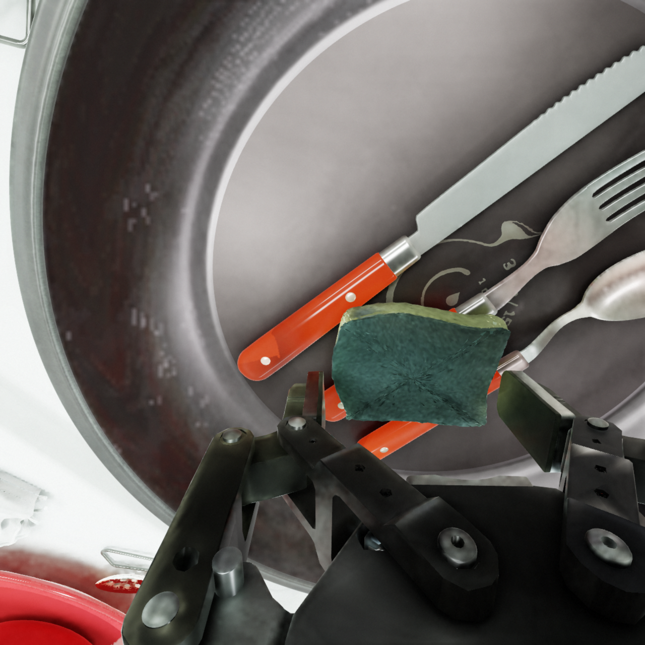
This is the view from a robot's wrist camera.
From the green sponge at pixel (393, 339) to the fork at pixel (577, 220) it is three inches.
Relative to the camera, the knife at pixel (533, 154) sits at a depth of five inches.
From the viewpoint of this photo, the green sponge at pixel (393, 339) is six inches away.
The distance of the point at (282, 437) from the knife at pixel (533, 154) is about five inches.
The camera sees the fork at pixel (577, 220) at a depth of six inches.
